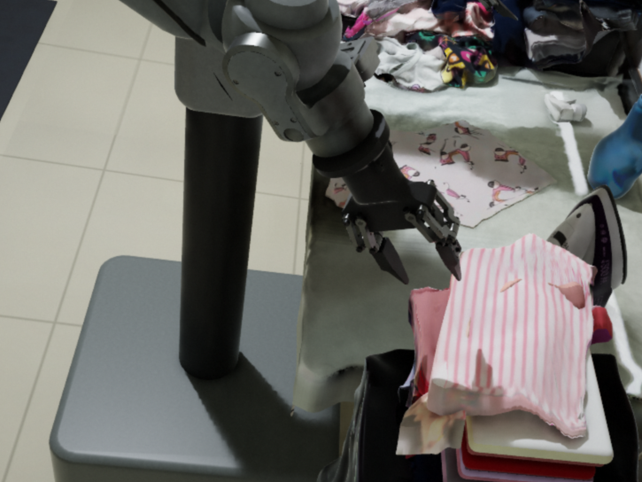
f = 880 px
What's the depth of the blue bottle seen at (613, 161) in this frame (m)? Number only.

1.51

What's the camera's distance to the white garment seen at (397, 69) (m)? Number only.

1.70

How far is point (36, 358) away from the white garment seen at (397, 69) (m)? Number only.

1.16

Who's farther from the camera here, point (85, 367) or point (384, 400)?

point (85, 367)

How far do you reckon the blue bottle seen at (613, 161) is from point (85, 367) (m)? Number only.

1.15

